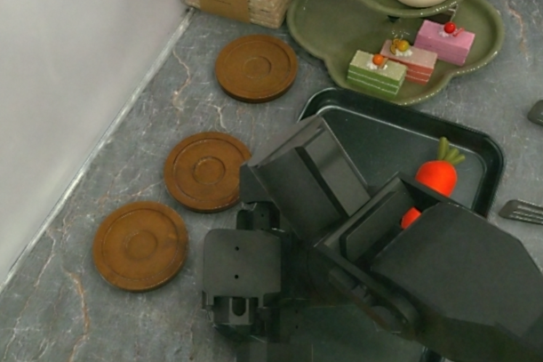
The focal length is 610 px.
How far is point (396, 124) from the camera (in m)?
0.75
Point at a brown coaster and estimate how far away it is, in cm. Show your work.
Pixel: (146, 256)
Edges: (92, 247), (189, 247)
Span in the image = 189 - 92 = 97 px
Actual span ≈ 11.2 cm
Depth = focal length * actual span / span in the image = 610 * 11.2 / 97 = 70.4 cm
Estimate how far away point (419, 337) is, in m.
0.34
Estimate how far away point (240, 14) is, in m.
0.85
